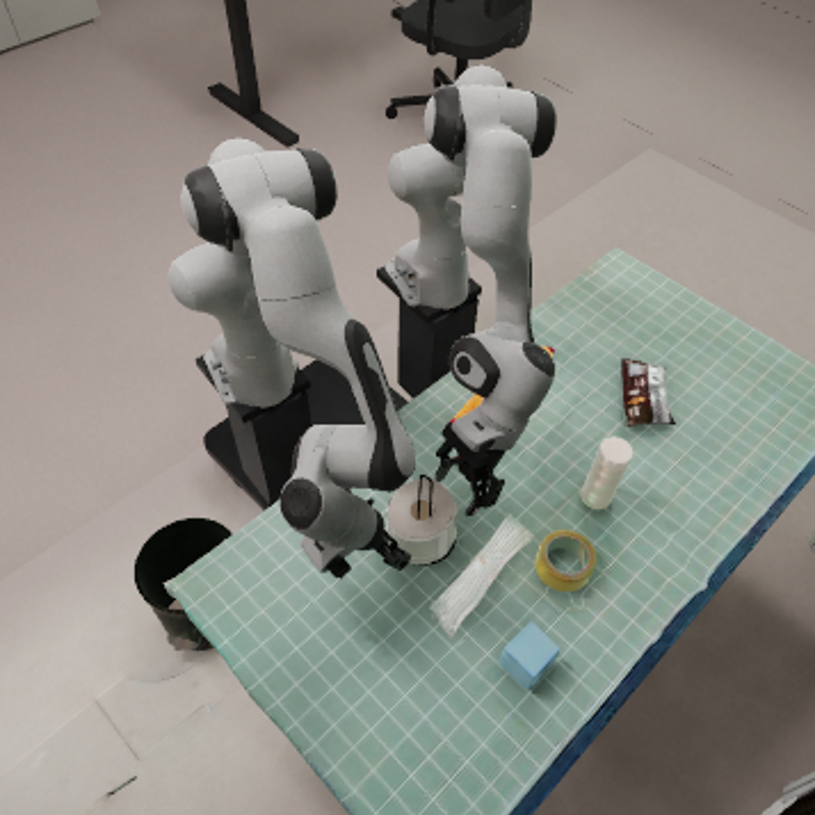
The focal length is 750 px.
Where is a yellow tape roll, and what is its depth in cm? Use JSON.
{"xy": [578, 542], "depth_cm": 140.5}
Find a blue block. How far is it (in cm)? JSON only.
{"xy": [533, 642], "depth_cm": 126.2}
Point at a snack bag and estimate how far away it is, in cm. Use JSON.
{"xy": [654, 405], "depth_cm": 161.7}
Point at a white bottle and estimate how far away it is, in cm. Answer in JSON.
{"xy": [606, 480], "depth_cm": 141.5}
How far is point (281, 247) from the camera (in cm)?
97.9
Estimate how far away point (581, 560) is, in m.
1.428
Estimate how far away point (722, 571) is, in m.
1.428
